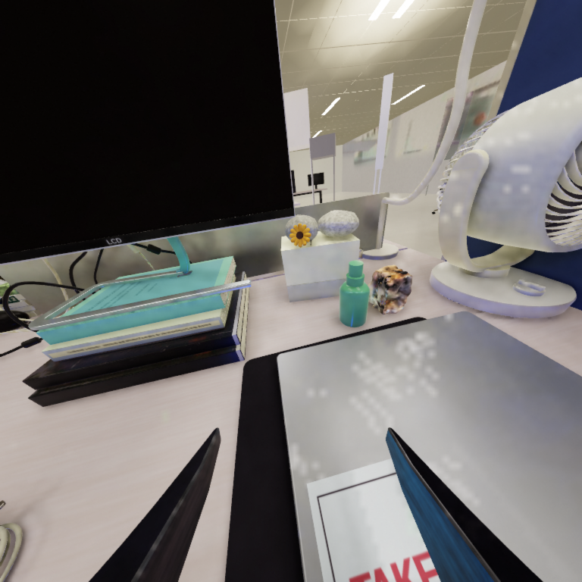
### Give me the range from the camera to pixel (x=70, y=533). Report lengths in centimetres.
Relative to the camera, pixel (x=70, y=533) sits at a depth of 14.8 cm.

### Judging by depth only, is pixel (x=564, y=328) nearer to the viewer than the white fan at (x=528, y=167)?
no

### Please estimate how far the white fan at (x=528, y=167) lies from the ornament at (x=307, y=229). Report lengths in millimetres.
Going straight from the white fan at (x=528, y=167) to the ornament at (x=307, y=229) covers 264 mm.

